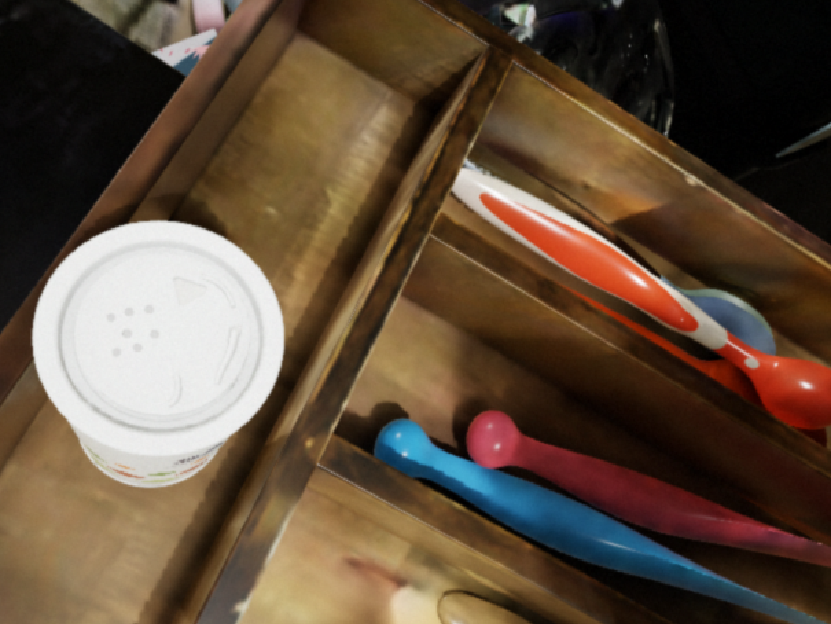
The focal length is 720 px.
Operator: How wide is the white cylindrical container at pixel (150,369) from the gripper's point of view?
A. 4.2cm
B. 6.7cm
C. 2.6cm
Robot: A
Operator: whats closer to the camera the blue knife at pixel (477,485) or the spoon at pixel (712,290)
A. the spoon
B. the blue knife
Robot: B
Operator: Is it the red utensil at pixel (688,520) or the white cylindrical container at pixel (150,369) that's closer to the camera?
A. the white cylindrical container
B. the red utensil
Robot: A
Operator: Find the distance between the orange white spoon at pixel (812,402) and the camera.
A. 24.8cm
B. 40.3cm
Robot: A
